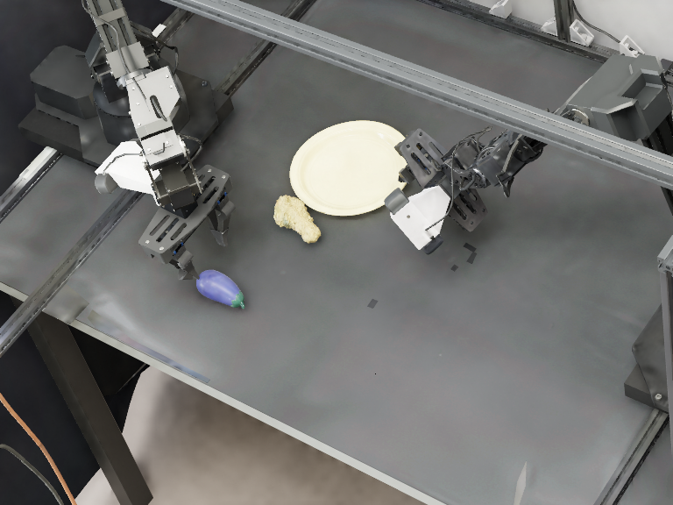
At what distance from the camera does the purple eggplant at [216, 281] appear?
2.4 m
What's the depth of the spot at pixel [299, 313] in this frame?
2.4 m
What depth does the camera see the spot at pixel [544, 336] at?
2.3 m
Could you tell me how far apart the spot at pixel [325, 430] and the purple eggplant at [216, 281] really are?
0.3 m
